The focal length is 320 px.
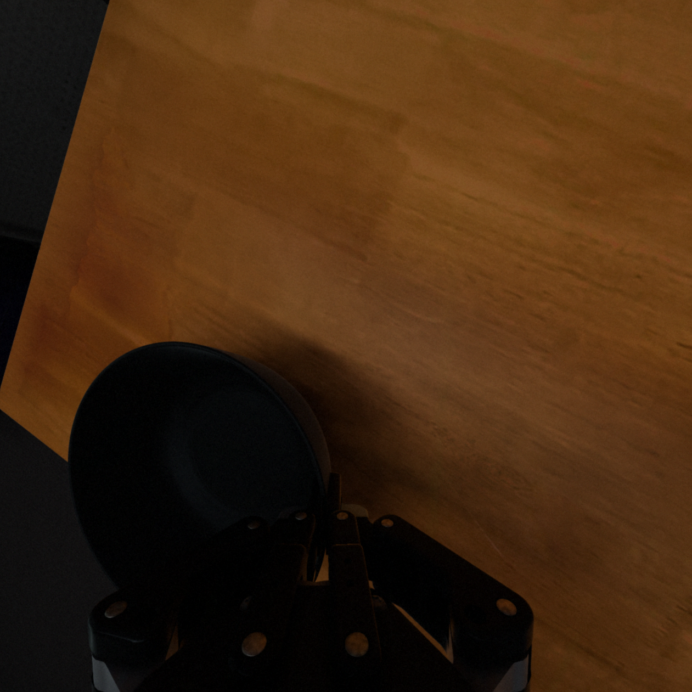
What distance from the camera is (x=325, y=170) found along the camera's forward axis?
0.227 m

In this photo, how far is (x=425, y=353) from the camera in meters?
0.221

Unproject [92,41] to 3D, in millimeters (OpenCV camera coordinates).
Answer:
(-822, -986, 1026)

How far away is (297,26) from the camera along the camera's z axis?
223 mm

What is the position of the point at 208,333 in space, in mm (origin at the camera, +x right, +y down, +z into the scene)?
(-113, -11, 263)

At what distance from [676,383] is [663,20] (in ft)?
0.658

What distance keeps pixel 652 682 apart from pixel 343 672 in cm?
27.0

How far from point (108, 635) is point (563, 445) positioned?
235 mm

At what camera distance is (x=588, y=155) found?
0.188 metres

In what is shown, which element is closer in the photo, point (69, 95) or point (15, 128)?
point (15, 128)

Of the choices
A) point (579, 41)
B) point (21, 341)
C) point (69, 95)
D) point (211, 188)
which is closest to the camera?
point (579, 41)

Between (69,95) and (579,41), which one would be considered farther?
(69,95)

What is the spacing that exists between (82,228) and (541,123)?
0.368 m

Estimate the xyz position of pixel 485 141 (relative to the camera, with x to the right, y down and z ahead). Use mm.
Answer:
(87, -128, 200)

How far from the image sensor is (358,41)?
0.702ft

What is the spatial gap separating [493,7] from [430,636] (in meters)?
0.423

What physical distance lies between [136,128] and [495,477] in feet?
1.268

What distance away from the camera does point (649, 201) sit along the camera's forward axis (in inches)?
7.19

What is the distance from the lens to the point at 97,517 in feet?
0.674

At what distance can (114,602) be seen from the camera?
0.094 meters

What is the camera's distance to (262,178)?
0.239 metres

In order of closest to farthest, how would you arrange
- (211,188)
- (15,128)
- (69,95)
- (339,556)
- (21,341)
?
(339,556) < (211,188) < (21,341) < (15,128) < (69,95)

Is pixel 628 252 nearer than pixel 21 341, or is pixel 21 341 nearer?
pixel 628 252
